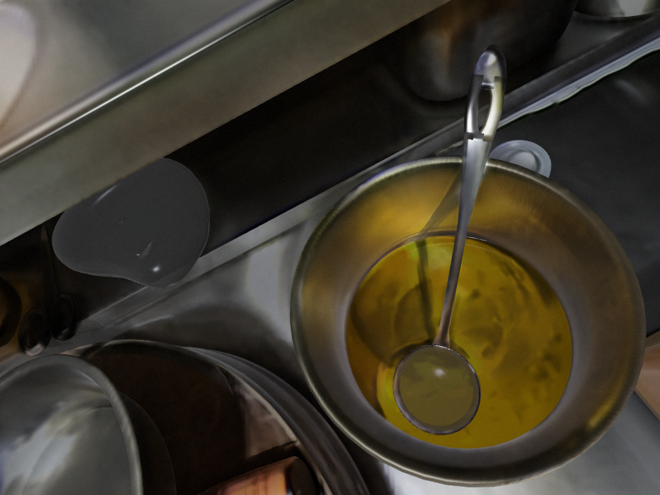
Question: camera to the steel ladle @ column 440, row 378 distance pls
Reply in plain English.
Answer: Around 28.7 cm.

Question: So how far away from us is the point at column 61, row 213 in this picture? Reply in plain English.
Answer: 46.1 cm, roughly.

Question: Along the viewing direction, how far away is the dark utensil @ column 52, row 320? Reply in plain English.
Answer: 38.5 cm from the camera.

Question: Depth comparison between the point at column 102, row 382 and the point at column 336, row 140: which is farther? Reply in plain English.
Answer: The point at column 336, row 140 is farther.

